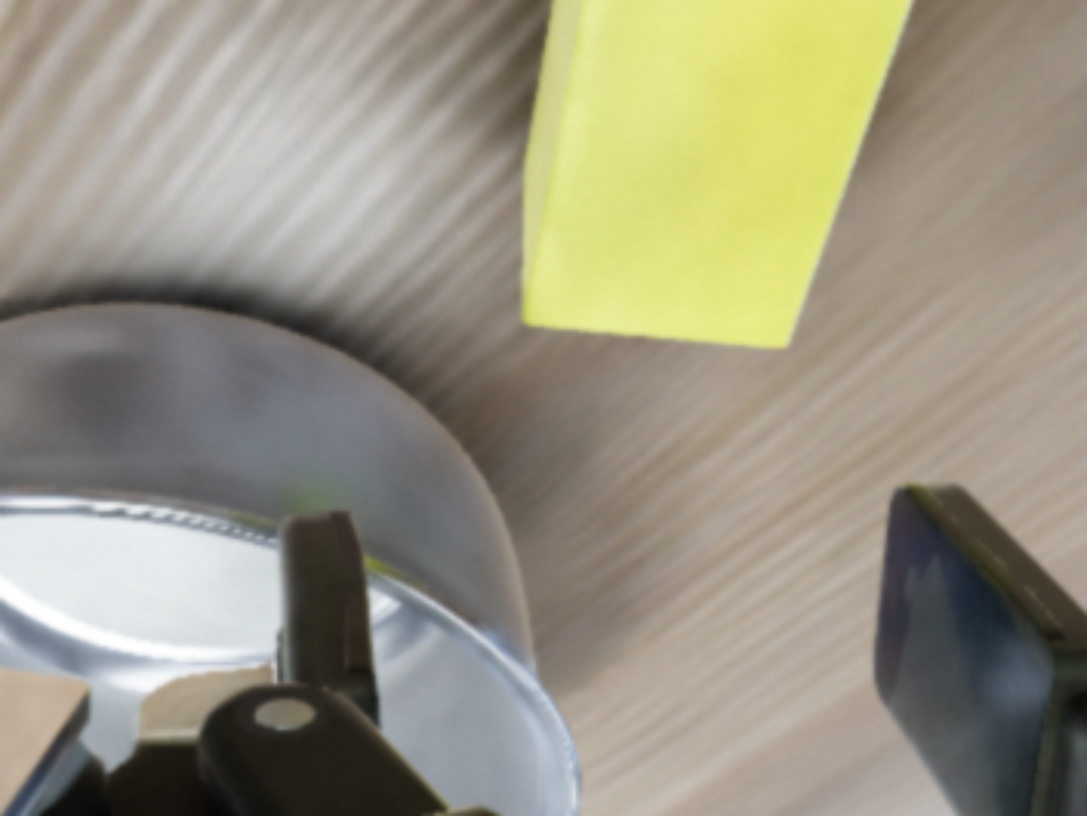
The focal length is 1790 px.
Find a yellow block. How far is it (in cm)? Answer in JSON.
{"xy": [703, 26], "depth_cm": 16.4}
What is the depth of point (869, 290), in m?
0.225
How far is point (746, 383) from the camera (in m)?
0.240
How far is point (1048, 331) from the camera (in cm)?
22.7
